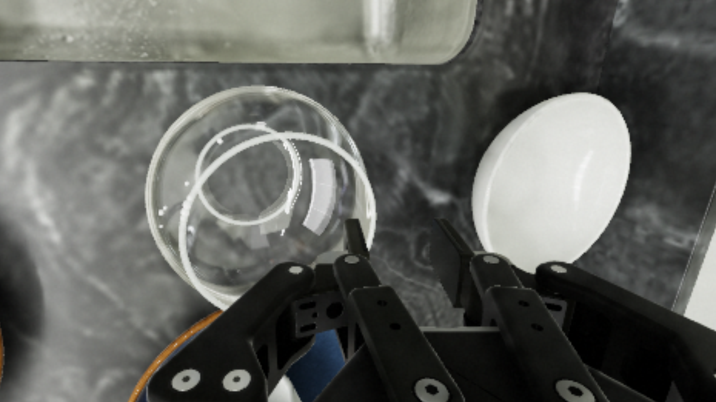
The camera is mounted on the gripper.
1. Relative to the camera, is the white bowl seen at (558, 176) farther off than the surface at (602, 344)? Reply YES or NO.
YES
2. Find the distance between the surface at (163, 379) and the camera. Answer in a sentence.
The surface at (163, 379) has a depth from the camera of 7.3 cm.
3. How long would a straight line from the surface at (20, 151) to the white bowl seen at (558, 176) be? Answer in a sentence.
The distance from the surface at (20, 151) to the white bowl seen at (558, 176) is 39.4 cm.
